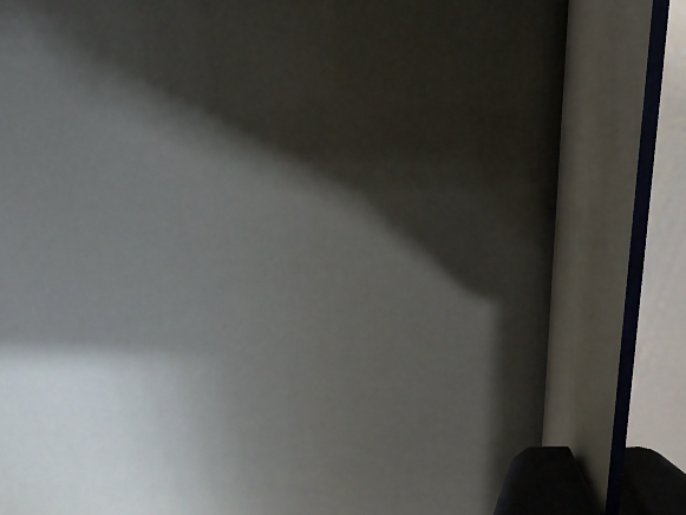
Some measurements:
### Estimate how far from the lens the point at (25, 11) is. [centimeters]
approximately 9.3 centimeters

### Range to the point at (474, 319), in centimeters?
approximately 10.4 centimeters

### How far is the point at (539, 349) located from the point at (58, 282), in centimeters?
approximately 3.5 centimeters

### What is the depth value of the point at (58, 282), in centimeters?
approximately 10.4 centimeters

